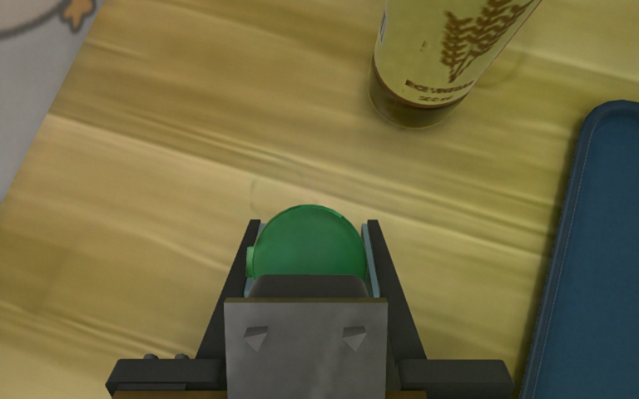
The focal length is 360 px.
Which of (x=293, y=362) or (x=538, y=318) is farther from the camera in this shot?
(x=538, y=318)

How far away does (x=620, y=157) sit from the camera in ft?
0.756

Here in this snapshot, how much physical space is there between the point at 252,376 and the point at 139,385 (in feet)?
0.139

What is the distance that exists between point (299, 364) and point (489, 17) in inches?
5.36

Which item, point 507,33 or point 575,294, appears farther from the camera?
point 575,294

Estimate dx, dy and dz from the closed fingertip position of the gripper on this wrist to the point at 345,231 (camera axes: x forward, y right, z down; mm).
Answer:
(-45, 10, -12)

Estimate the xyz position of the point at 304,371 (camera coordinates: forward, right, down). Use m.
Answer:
(0.062, -0.003, 0.029)

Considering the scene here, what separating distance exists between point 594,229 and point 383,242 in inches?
6.58

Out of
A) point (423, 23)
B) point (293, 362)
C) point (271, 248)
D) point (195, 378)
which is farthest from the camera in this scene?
point (423, 23)

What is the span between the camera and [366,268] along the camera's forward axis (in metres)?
0.109

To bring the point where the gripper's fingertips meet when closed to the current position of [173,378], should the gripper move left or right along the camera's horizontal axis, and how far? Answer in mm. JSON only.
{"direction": "left", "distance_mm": 33}

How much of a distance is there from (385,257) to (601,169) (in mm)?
188

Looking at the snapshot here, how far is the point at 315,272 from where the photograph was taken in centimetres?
10.7

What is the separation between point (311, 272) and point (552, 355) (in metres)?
0.180

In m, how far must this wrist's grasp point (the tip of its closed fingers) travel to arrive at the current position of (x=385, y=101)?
0.109

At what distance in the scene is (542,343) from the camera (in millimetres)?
199

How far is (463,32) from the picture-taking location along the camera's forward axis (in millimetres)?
142

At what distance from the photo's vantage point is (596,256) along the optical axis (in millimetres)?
218

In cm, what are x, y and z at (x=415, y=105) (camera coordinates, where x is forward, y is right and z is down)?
(20.4, 5.4, -5.3)

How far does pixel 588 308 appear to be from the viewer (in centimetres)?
21.2

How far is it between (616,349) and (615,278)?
1.58 inches

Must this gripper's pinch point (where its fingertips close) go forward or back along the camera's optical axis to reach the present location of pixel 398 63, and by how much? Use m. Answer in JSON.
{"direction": "forward", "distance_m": 0.024}

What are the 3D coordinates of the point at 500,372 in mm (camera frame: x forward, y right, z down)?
(88, 44, 42)

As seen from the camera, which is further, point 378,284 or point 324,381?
point 378,284

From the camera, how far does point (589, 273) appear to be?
216 millimetres

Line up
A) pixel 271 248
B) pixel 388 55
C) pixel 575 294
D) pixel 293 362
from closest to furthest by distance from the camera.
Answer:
pixel 293 362 < pixel 271 248 < pixel 388 55 < pixel 575 294

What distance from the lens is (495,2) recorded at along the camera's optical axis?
12.6cm
